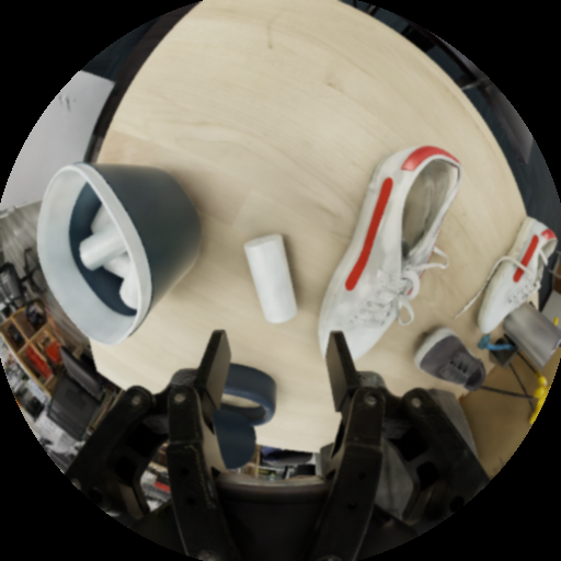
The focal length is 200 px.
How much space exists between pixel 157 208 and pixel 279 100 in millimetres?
141

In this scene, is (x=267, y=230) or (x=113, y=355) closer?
(x=267, y=230)

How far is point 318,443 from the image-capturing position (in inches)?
16.58

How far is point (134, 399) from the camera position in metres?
0.05

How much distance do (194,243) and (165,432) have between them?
0.479 ft

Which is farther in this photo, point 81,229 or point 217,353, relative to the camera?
point 81,229

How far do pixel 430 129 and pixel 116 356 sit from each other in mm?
594

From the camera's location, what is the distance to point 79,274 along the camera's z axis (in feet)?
0.43

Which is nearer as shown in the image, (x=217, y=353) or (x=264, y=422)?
(x=217, y=353)

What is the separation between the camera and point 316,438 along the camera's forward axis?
402 millimetres

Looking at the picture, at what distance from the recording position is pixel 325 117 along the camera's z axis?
13.5 centimetres

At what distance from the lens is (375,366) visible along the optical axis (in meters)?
0.27

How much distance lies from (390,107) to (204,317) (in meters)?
0.31

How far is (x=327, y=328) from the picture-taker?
195mm

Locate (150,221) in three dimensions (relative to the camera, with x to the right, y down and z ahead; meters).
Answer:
(-0.080, -0.036, 0.102)

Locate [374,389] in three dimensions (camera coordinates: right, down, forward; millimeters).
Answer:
(34, 40, 60)

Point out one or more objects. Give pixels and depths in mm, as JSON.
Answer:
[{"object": "dark blue round container", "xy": [150, 239], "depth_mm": 99}, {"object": "dark shoe", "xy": [445, 352], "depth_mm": 207}, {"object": "white red shoe", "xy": [393, 268], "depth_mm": 121}]

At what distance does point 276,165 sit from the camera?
0.16 metres
